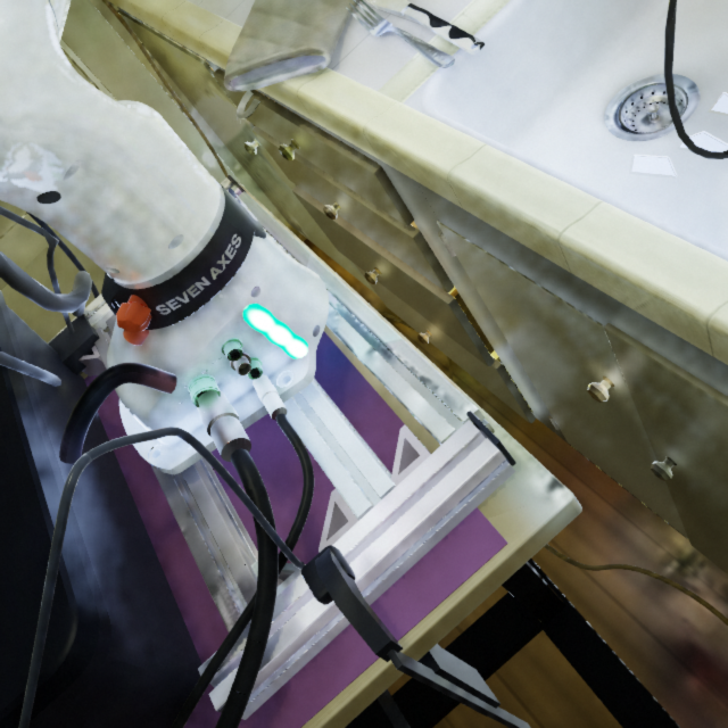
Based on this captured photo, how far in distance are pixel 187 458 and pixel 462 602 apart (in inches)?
10.10

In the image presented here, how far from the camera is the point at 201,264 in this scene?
566 millimetres

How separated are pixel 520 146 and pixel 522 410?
1.989 ft

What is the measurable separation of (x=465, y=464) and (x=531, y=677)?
99.3cm

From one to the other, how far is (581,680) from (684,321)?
958 mm

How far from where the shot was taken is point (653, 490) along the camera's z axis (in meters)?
1.214

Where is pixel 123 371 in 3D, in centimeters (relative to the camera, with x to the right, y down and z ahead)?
(-17.7, 0.5, 56.5)

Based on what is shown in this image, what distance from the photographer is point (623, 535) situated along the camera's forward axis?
1.438m

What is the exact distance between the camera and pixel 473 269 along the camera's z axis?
1021mm

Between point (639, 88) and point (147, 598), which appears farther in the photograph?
point (639, 88)

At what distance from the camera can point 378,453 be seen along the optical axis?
63.9cm

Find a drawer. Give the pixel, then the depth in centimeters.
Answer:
(317, 146), 112.0 centimeters

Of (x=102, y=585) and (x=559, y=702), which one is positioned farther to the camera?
(x=559, y=702)

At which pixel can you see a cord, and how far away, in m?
(63, 504), 0.371 m

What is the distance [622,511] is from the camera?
1.461m

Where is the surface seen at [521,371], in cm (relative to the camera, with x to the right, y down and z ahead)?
(26.8, 1.3, 130.7)

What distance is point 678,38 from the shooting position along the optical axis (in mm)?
998

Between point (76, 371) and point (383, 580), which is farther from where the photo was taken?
point (76, 371)

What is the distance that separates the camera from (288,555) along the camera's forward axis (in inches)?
21.59
